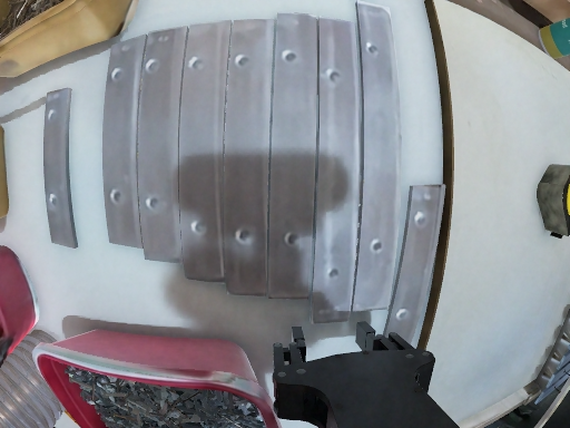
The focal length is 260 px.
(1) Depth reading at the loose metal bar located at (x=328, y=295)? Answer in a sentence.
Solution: That's 181mm.
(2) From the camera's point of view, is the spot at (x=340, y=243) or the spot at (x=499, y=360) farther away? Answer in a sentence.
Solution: That's the spot at (x=499, y=360).
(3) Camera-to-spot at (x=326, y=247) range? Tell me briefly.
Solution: Estimated at 174mm.
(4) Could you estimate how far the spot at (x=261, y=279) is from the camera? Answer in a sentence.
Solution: The spot at (x=261, y=279) sits about 176mm away.
